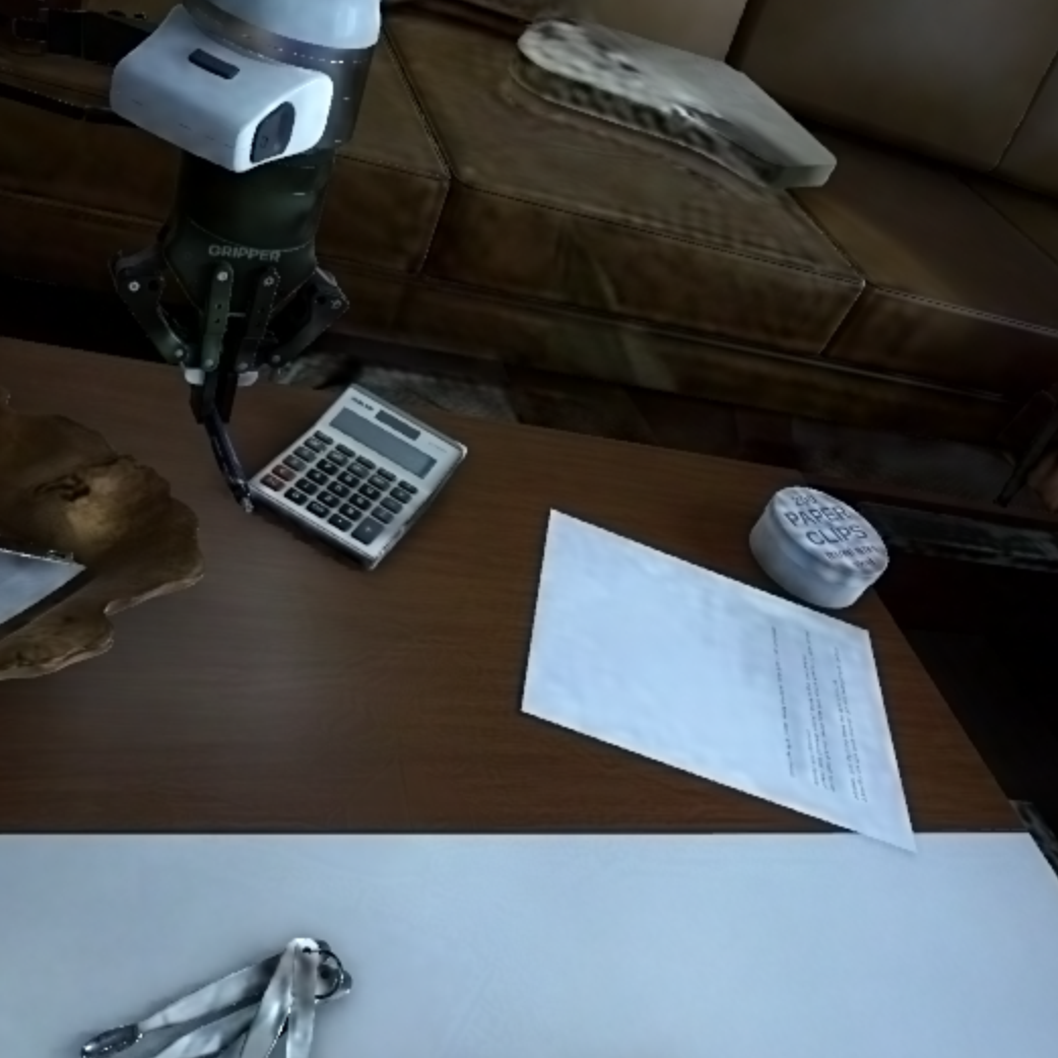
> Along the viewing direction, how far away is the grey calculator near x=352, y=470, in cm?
Its depth is about 71.1cm.
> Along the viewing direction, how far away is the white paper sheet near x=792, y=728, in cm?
Its depth is about 70.6cm.
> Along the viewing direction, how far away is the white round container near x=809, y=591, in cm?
Its depth is about 81.4cm.
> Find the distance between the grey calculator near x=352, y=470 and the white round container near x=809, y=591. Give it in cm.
About 37.9cm, straight-line.
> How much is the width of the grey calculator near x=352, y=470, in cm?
That'd be about 10.3cm.
